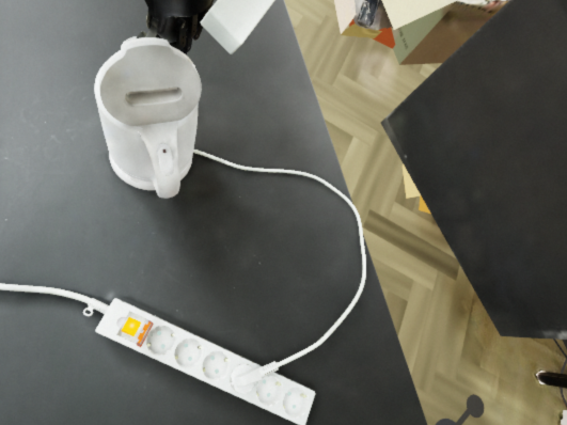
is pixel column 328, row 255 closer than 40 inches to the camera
yes

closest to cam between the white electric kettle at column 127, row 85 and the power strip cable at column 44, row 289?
white electric kettle

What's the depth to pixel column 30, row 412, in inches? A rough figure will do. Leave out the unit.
17

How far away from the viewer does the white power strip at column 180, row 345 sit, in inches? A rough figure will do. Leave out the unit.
19

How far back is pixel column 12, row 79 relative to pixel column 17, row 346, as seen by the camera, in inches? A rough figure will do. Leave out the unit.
4

